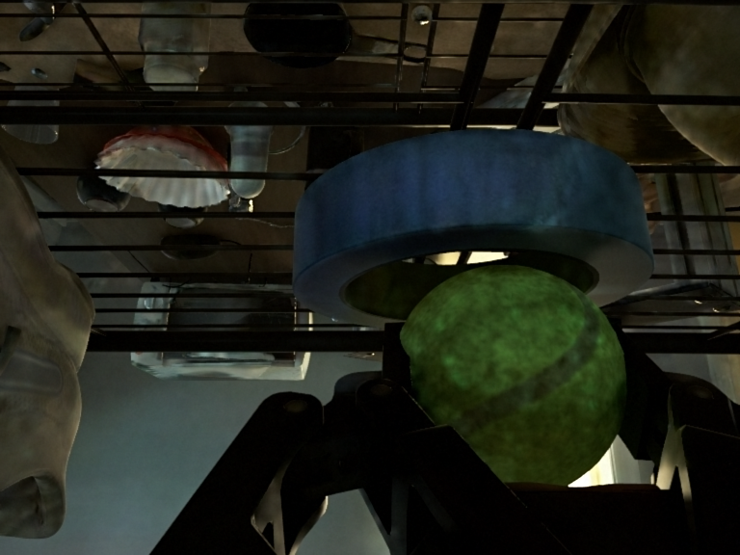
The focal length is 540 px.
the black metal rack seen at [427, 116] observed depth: 40.3 cm
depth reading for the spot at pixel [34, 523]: 22.3 cm
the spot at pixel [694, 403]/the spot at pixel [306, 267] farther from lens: the spot at pixel [306, 267]
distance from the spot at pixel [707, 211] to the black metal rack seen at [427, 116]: 24.3 cm
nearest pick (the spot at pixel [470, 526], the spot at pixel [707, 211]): the spot at pixel [470, 526]
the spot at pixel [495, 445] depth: 12.5 cm
